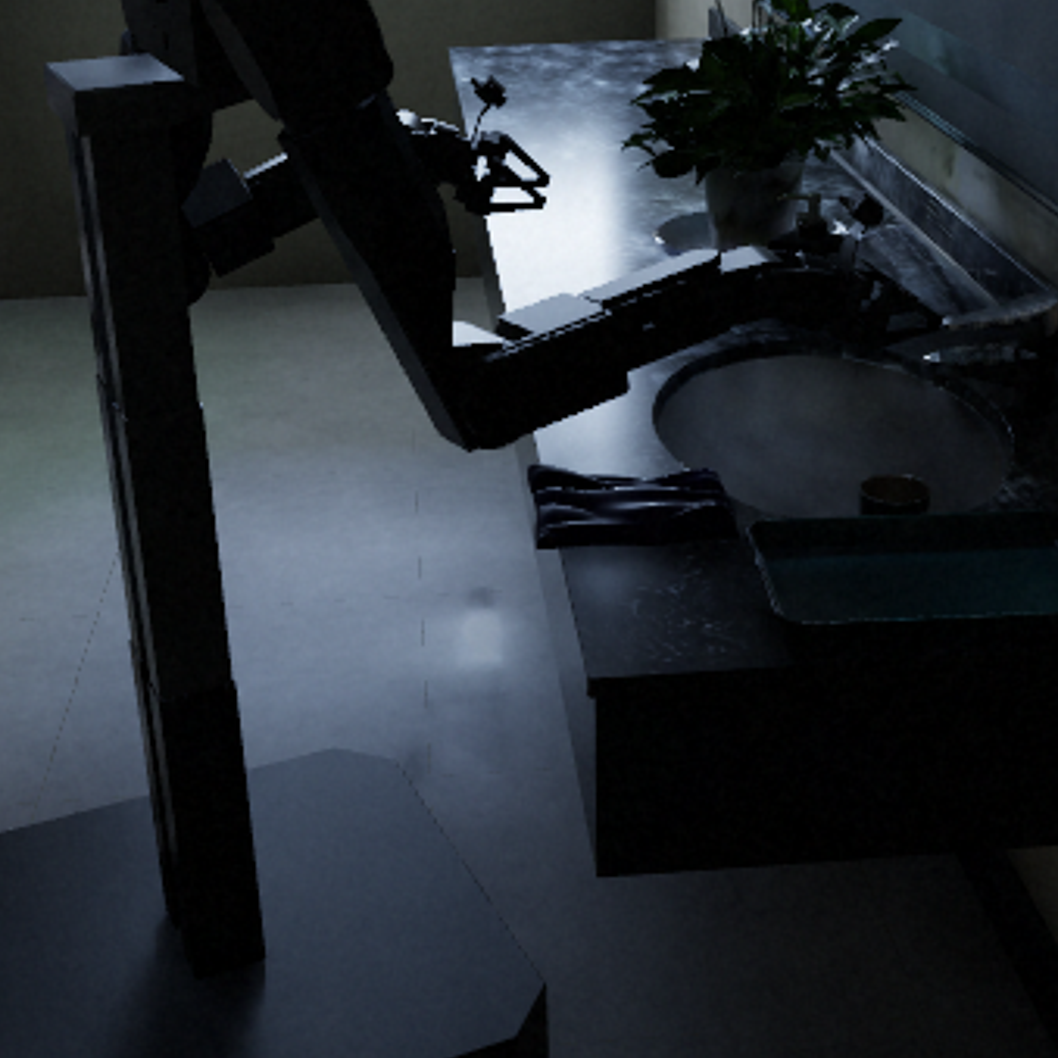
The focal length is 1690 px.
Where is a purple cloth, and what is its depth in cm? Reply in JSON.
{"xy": [700, 491], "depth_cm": 155.6}
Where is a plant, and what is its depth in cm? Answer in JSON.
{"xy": [741, 117], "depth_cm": 214.6}
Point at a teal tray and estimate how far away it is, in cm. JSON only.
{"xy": [947, 563], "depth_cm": 143.5}
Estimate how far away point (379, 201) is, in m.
1.411
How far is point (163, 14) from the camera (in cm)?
150.9
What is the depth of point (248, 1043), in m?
1.744
